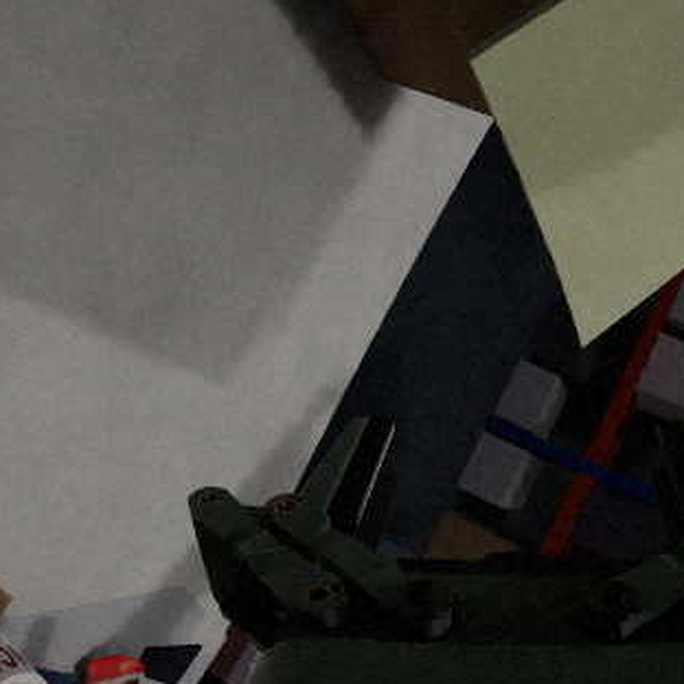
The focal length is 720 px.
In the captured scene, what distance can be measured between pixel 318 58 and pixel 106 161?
11.10 inches

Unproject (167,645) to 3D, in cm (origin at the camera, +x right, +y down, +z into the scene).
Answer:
(-27.4, 44.0, 98.0)

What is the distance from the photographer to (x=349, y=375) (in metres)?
1.130

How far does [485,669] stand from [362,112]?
2.693 feet

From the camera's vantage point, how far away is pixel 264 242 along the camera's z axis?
813 mm

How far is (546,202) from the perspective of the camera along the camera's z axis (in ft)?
1.250

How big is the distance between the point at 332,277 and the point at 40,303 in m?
0.455

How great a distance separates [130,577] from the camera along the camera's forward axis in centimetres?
85.0

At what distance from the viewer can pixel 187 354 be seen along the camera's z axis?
0.785 m

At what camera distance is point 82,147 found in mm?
557

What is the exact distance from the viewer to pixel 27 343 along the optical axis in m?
0.595

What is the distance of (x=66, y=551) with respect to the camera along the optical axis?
2.412 feet

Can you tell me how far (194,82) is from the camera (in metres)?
0.620

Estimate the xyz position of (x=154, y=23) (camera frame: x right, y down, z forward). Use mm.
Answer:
(-170, -257, 551)

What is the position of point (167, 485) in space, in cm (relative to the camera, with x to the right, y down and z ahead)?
(-21.5, 17.3, 84.8)
